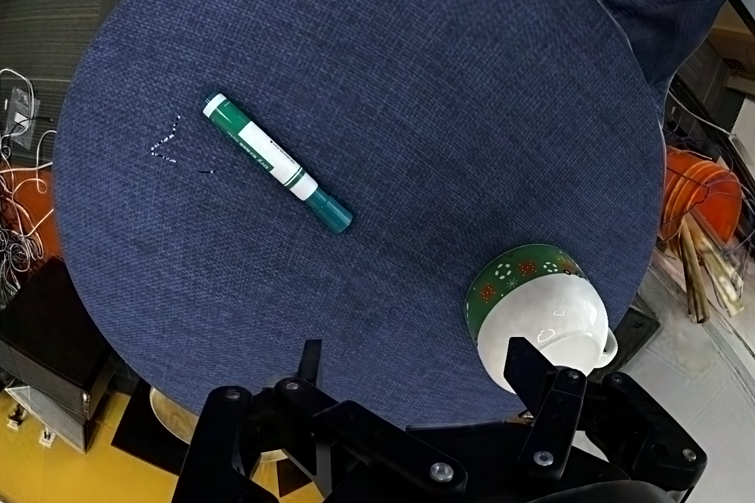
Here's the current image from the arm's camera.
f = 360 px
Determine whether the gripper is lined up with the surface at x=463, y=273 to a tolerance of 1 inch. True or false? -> false
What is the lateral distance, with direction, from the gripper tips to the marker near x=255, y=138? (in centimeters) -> left 9.1 centimeters
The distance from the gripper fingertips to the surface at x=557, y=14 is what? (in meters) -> 0.242 meters
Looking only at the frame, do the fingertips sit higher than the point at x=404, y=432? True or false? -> true
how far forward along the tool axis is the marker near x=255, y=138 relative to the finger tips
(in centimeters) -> 7.9 centimeters
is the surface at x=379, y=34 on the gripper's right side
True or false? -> false
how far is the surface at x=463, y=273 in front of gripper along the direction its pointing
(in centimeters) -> 13.3 centimeters
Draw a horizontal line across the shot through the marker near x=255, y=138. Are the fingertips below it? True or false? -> true
